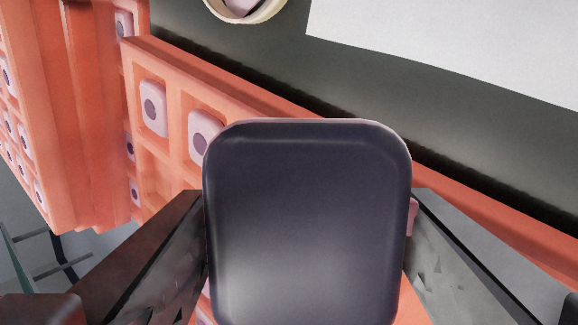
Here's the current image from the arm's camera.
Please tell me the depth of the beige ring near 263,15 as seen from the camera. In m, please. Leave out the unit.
0.180

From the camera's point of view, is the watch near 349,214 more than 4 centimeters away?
yes

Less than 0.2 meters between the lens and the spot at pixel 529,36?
yes

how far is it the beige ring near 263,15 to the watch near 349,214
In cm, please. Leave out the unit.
15.8

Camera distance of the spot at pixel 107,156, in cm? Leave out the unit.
43.8

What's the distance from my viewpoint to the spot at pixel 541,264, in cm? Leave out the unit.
11.1

